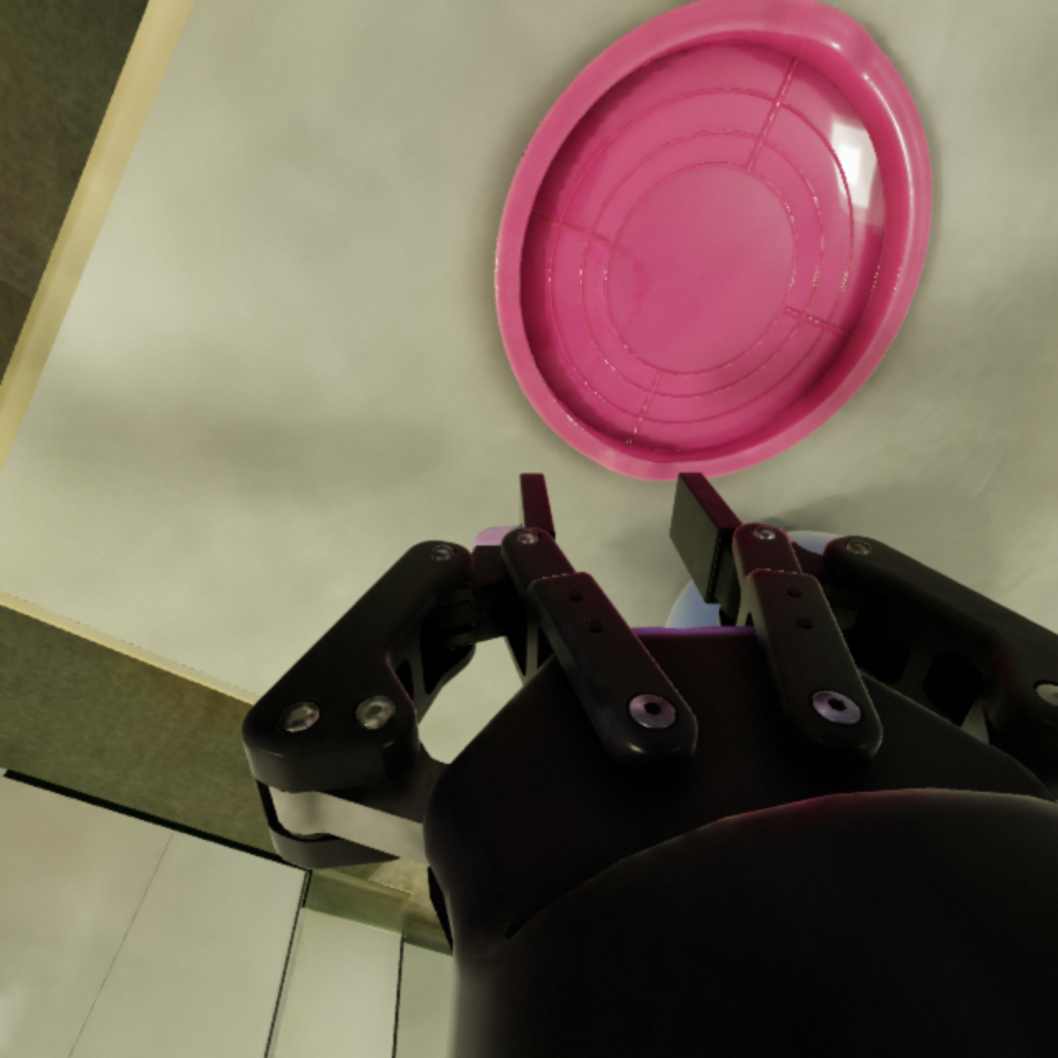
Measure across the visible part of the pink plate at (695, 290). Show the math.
Real span ≈ 17.4 cm
Opposite edges: (498, 240), (928, 240)
Apparent span = 928 − 498 = 430 px
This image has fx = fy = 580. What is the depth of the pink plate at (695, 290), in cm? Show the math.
Distance = focal length × real span ÷ apparent span = 580 × 17.4 ÷ 430 = 23.5 cm
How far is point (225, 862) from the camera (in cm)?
149.6
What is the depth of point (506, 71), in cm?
20.7
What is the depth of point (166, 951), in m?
1.286
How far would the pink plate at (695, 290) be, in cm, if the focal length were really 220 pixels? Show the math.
Distance = focal length × real span ÷ apparent span = 220 × 17.4 ÷ 430 = 8.9 cm
